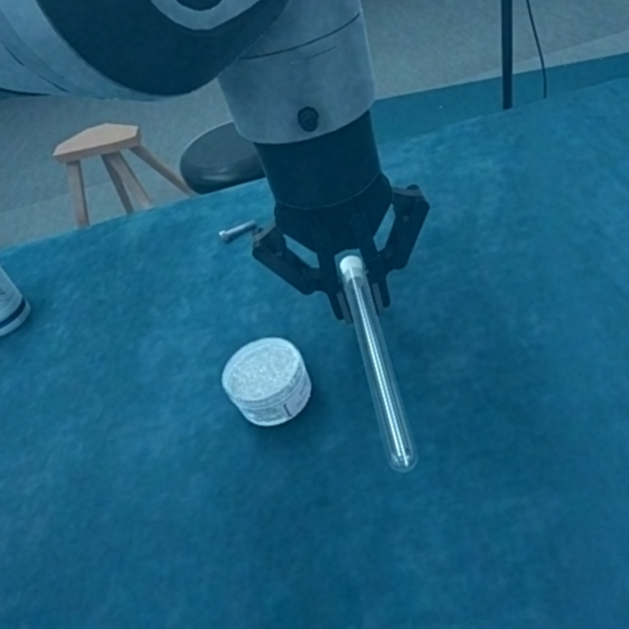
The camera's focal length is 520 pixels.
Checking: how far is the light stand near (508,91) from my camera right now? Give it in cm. 95.5 centimetres.
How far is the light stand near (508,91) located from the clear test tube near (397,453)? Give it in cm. 86.5 centimetres.
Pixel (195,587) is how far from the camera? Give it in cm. 33.3 centimetres.
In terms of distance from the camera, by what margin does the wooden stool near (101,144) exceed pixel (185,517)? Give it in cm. 140.3 centimetres.
